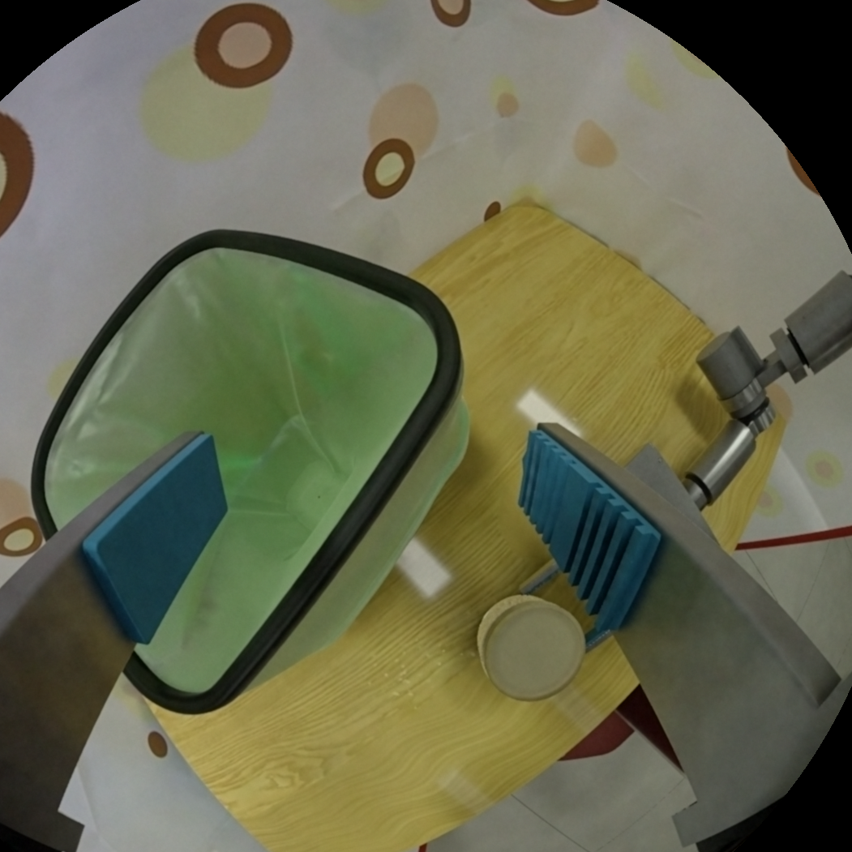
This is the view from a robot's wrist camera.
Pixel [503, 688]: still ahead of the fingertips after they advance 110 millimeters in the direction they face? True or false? False.
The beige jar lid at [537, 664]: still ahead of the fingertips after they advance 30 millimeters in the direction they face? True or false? True.
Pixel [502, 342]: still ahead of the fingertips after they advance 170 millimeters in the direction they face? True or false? True.
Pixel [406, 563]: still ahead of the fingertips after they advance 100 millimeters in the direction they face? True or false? True.
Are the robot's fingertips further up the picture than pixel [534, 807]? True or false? True.
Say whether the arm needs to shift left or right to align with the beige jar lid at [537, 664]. right
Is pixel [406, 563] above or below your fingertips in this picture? Below.
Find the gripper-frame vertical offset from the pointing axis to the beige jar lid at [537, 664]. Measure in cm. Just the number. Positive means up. -19.7
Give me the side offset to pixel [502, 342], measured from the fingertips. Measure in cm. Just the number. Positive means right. 16.0
